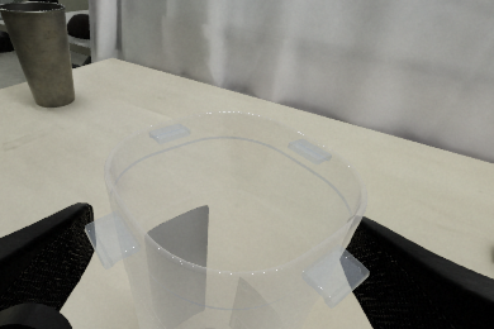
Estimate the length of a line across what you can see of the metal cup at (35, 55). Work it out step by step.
True size ≈ 16.0 cm
Edge pixels: (30, 1), (41, 107)
Size in pixels = √((41 - 30)² + (107 - 1)²) = 107 px
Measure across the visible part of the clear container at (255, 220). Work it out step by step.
True size ≈ 6.9 cm
Edge pixels: (85, 228), (354, 230)
Size in pixels = √((354 - 85)² + (230 - 228)²) = 269 px
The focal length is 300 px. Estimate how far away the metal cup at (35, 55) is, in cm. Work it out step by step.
Depth = focal length · true size / size in pixels = 300 · 16.0 / 107 = 44.9 cm
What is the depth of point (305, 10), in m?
0.477
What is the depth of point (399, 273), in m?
0.086
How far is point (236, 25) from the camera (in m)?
0.545
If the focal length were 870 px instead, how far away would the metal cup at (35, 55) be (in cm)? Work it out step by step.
Depth = focal length · true size / size in pixels = 870 · 16.0 / 107 = 130.1 cm
